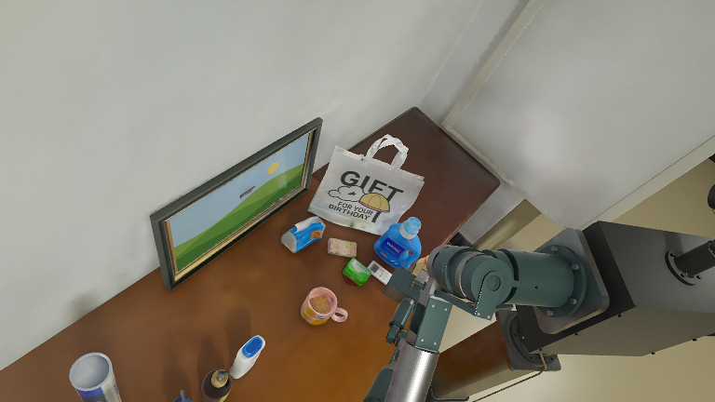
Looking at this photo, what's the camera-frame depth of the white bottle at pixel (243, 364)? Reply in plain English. Estimated at 1.15 meters.
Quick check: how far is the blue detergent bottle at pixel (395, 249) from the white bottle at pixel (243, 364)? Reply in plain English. Just about 0.67 meters.
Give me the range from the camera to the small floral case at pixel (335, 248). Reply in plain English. 1.60 meters from the camera.
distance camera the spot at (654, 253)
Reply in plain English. I'd say 0.78 meters.
